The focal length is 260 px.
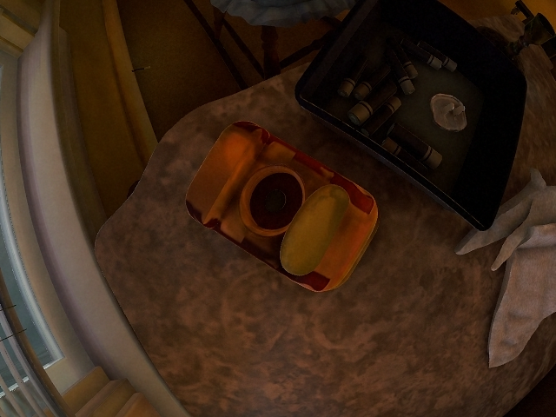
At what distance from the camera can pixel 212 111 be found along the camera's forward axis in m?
0.202

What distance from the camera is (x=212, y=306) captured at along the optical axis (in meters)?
0.201

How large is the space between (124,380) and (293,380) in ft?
0.775

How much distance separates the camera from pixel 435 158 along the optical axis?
7.03 inches

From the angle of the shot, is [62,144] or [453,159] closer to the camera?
[453,159]

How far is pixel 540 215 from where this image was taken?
0.152m

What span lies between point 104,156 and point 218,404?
51.0 centimetres

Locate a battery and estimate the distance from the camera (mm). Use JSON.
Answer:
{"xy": [379, 120], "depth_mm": 184}

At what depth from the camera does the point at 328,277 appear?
0.482ft

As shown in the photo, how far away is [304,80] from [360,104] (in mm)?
58

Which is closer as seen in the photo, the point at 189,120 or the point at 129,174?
the point at 189,120

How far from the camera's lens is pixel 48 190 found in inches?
10.27

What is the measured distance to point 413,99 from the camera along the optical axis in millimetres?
193

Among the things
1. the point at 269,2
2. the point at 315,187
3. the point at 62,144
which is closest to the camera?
the point at 315,187

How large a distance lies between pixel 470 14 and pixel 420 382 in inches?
58.12

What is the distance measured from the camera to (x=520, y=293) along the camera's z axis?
0.172 m

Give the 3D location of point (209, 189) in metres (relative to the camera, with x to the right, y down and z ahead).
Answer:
(-0.038, -0.010, 0.139)

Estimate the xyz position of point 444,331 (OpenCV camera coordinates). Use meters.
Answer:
(0.160, 0.118, 0.194)
